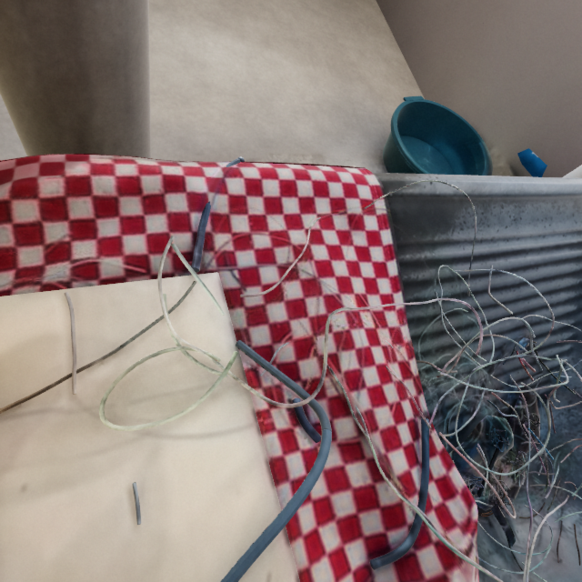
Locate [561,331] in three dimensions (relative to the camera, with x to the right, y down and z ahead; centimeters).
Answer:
(38.5, 5.8, 49.6)

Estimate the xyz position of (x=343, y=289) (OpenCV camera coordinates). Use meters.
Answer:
(0.039, -0.001, 0.262)

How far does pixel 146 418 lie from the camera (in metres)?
0.175

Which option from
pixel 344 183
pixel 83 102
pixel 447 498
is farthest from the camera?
pixel 83 102

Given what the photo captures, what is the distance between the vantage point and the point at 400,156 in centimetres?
156.1

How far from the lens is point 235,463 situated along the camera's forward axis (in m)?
0.183

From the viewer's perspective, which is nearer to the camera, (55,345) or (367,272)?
(55,345)

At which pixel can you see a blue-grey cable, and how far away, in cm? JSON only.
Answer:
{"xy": [289, 507], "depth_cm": 13.7}

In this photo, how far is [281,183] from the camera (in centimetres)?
27.1

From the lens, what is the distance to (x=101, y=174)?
0.220 m

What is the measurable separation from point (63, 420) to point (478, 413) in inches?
17.65

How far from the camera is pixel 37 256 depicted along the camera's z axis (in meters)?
0.205

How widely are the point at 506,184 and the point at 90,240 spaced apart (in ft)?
1.375

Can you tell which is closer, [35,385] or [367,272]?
[35,385]

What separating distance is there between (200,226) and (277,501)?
17.0cm

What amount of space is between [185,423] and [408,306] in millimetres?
252

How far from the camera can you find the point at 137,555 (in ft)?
0.502

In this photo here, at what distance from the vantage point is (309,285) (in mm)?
253
